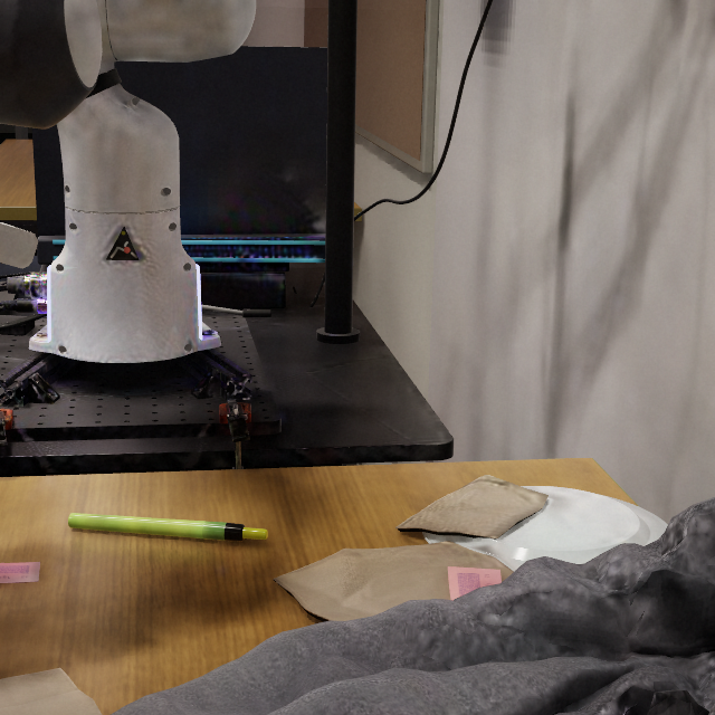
<question>I want the one farther from the camera, the pink packet at pixel (6, 574) or the spot at pixel (219, 498).</question>
<answer>It's the spot at pixel (219, 498).</answer>
<question>The pink packet at pixel (6, 574) from the green highlighter at pixel (227, 528), distance?</question>
<answer>I get 160 mm.</answer>
<question>Could you check which is nearer to the camera, the green highlighter at pixel (227, 528) or the spot at pixel (389, 103)?</question>
<answer>The green highlighter at pixel (227, 528) is closer to the camera.</answer>
